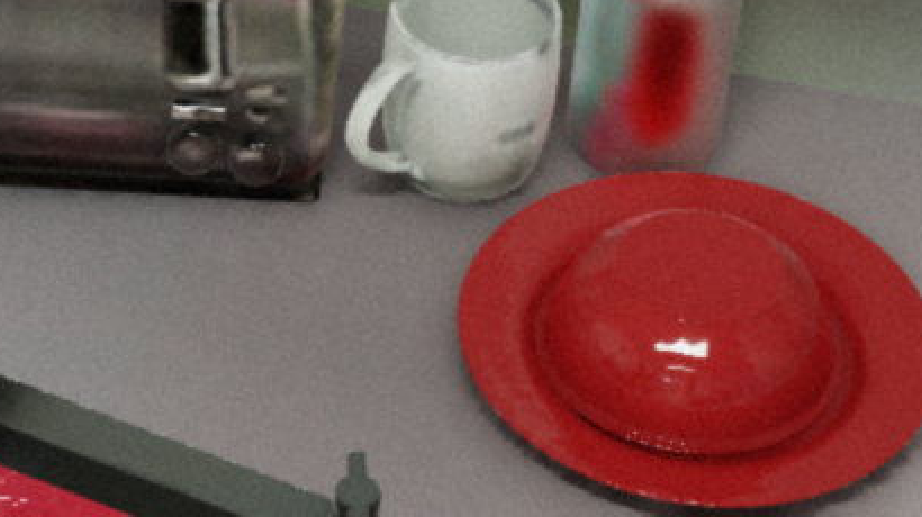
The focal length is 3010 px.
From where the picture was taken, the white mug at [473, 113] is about five feet away.
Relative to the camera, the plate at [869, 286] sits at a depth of five feet.
